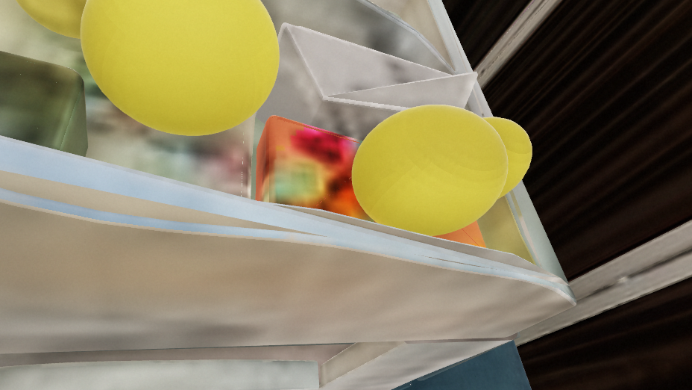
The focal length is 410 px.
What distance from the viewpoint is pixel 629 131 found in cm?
53.3

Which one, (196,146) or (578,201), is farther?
(578,201)

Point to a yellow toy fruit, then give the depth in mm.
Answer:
(200, 46), 63 mm

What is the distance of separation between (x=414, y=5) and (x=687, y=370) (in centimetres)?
52.9

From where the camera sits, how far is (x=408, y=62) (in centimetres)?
11.4

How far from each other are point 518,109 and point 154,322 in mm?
781

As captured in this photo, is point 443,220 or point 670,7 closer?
point 443,220

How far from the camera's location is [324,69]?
0.337 ft

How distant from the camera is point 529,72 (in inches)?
29.01

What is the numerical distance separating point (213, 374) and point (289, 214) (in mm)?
86

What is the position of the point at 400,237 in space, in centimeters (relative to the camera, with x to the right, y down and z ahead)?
(0.9, 0.7, 6.8)

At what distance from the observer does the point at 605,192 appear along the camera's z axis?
0.552 m

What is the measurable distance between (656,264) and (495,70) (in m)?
0.513

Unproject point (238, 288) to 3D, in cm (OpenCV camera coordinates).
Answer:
(-1.6, 1.4, 6.3)

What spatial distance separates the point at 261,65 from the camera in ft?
0.233

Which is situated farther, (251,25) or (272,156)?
(272,156)

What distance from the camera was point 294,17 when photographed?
11.7 cm

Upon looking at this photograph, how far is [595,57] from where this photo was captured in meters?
0.610
